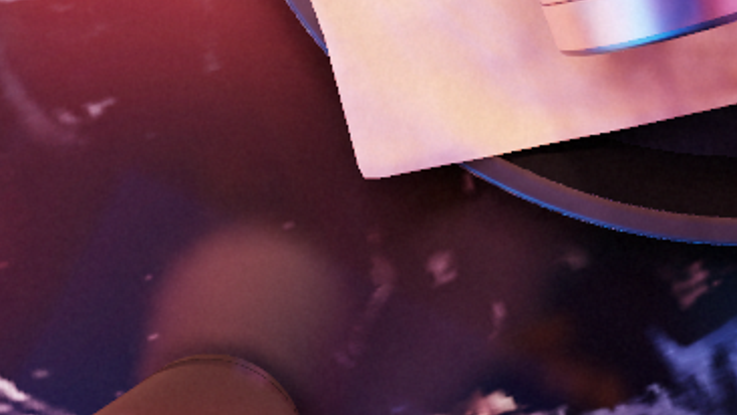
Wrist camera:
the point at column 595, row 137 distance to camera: 13.6 inches
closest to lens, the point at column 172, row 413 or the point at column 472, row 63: The point at column 172, row 413
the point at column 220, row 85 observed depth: 13.5 inches
